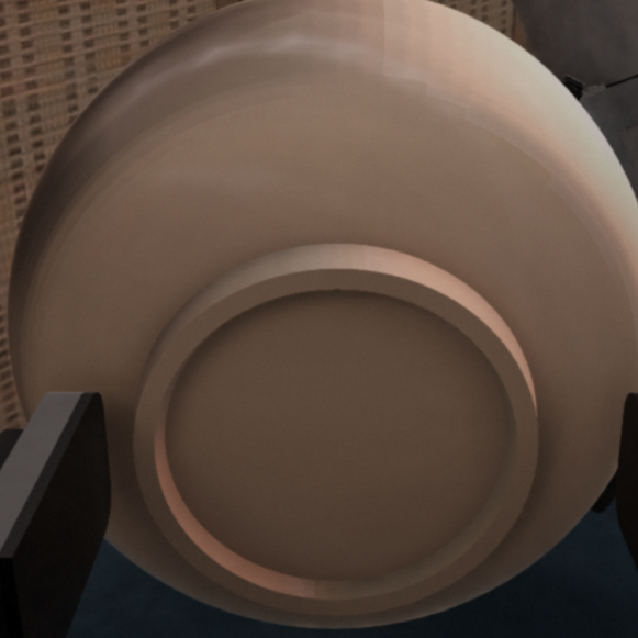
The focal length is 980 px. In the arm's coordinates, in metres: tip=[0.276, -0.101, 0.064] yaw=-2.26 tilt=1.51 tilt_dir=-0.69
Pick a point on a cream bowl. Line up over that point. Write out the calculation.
Cream bowl: at (350, 183)
Spot straight below the gripper: (361, 596)
Offset right in the picture ≈ -0.001 m
Offset up in the picture ≈ 0.008 m
Picture right, in the arm's axes = (cos(yaw), sin(yaw)) = (cos(-2.26), sin(-2.26)) = (-0.636, -0.772)
Picture up, in the arm's axes = (-sin(yaw), cos(yaw)) = (0.772, -0.636)
Move = offset right * picture right + offset up * picture up = -0.001 * (-0.636, -0.772) + 0.008 * (0.772, -0.636) = (0.007, -0.004) m
New position = tip + move = (0.276, -0.101) + (0.007, -0.004) = (0.283, -0.105) m
Distance to move = sqrt(0.007^2 + (-0.004)^2) = 0.008 m
Lined up already (within 0.02 m)? 0.008 < 0.02, so yes
